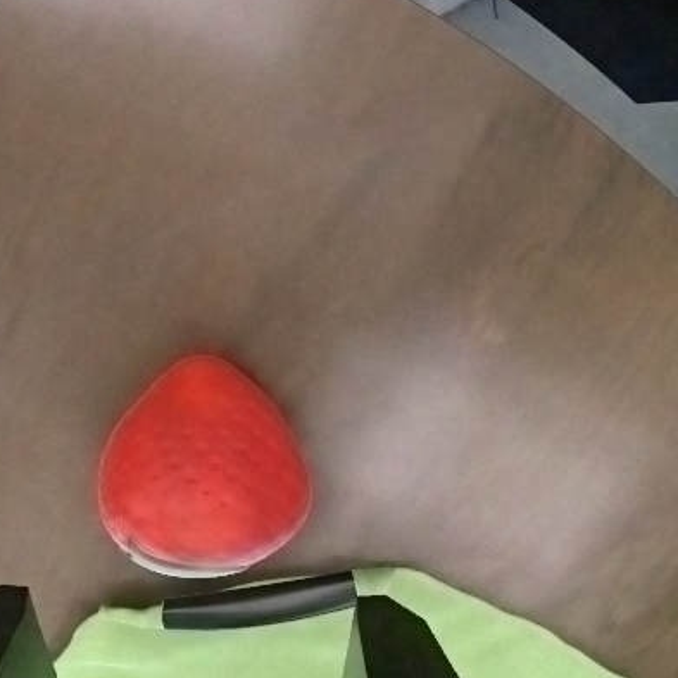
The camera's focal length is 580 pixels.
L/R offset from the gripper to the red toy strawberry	0.5cm left
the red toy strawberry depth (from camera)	10.5cm
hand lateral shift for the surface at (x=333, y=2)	2.6cm right
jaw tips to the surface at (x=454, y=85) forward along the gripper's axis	5.1cm
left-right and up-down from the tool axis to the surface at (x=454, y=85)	5.2cm right, 9.7cm up
